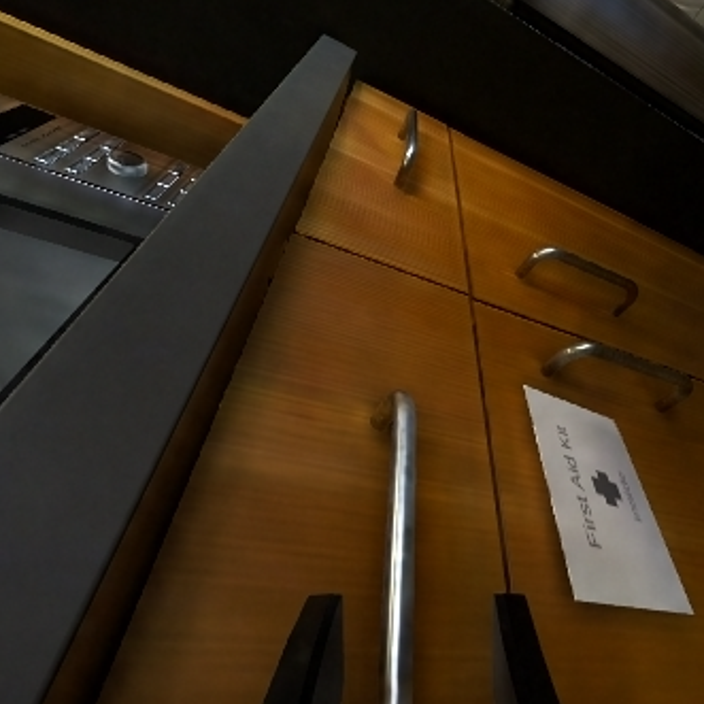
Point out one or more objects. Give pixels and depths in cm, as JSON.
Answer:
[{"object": "drawer", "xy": [407, 196], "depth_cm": 28.9}]

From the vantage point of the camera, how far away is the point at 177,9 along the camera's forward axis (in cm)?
40.5

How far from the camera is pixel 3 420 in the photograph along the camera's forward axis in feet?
0.37

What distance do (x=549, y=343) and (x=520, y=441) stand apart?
88 mm

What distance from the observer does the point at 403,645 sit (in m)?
0.10

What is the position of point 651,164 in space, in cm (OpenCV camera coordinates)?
(39.4, -24.6, 41.3)

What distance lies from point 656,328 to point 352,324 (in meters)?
0.29

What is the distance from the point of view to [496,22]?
1.130 feet

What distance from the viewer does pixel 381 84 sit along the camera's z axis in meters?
0.41

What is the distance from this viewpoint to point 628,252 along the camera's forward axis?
0.39 metres

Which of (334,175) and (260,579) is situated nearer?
(260,579)

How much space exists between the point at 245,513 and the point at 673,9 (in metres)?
0.56

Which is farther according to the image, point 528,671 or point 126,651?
point 126,651

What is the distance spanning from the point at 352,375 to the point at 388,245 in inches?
4.15

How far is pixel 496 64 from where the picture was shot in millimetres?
372

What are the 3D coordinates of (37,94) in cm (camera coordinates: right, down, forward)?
(-32.5, -28.6, 47.5)

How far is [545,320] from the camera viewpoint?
251 mm

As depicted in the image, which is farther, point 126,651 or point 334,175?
point 334,175
